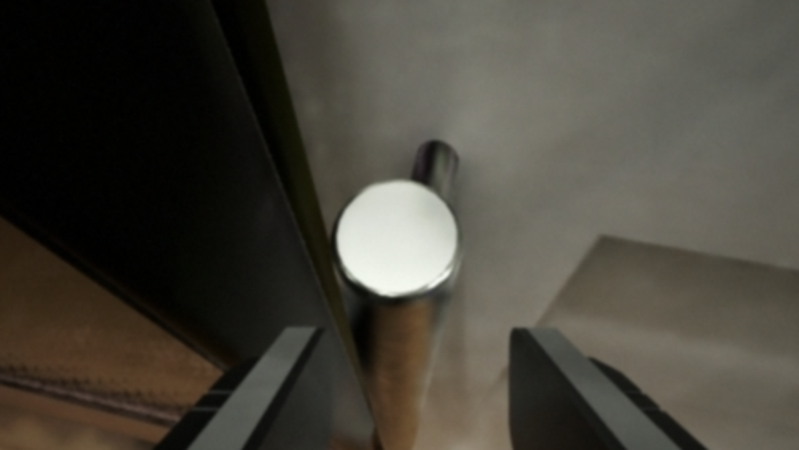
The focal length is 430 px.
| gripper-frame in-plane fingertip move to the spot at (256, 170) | Left by 0.03 metres; up by 0.04 metres. |
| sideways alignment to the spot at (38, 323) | Left by 0.09 metres. |
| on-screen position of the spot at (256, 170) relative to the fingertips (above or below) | Above. |
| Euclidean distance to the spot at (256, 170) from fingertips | 0.05 metres. |
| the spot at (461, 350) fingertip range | 0.08 metres. |
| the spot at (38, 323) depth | 0.10 metres. |
